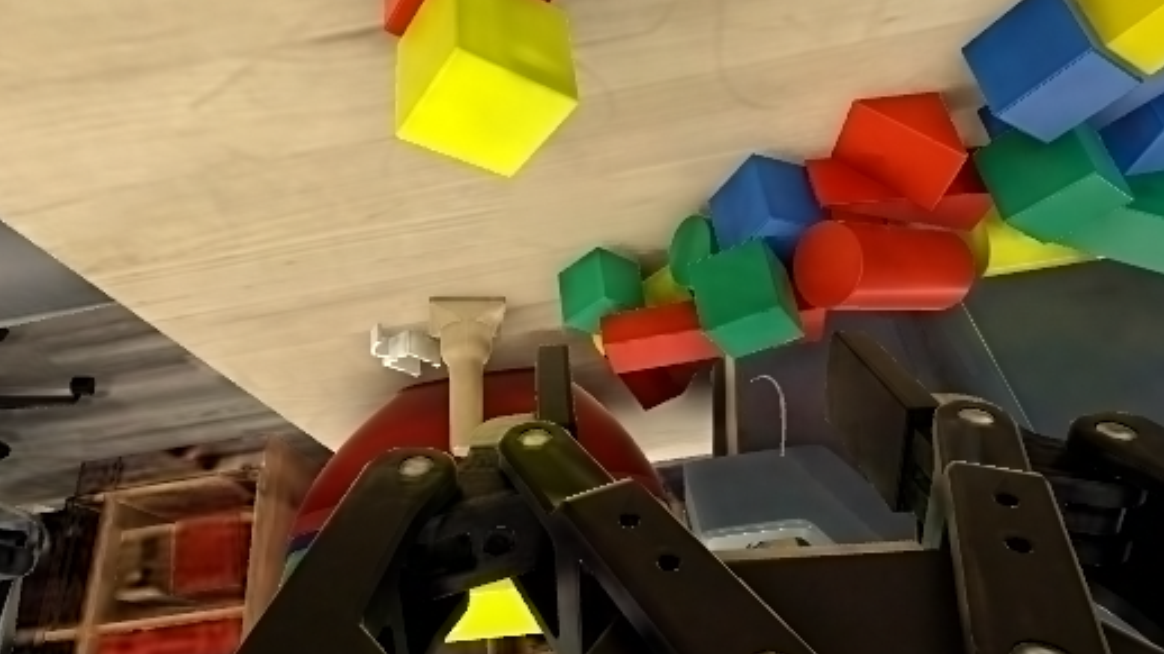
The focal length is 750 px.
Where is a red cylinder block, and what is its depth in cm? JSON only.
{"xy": [848, 282], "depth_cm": 24.7}
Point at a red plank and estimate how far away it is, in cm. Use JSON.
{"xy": [670, 329], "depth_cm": 29.8}
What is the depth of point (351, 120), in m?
0.24
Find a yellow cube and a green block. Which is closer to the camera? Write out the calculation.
Yellow cube: pixel (455, 97), depth ~ 15.5 cm
Green block: pixel (749, 279), depth ~ 26.1 cm
Compare the depths: 15.5 < 26.1
Closer to the camera: yellow cube
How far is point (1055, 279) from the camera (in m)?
0.33
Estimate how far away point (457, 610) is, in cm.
11.7
